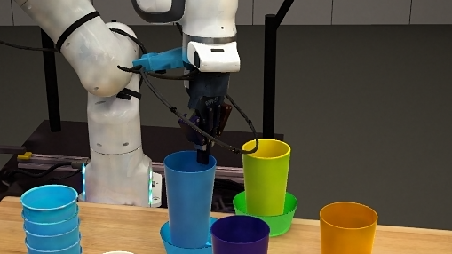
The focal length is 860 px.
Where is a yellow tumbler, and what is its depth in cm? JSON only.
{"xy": [269, 146], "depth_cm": 159.0}
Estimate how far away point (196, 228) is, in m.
1.456
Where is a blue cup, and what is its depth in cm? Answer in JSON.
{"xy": [68, 223], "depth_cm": 113.8}
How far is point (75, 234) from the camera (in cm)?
115.6
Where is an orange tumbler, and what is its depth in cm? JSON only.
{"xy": [347, 236], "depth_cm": 128.8}
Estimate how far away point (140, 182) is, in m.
1.850
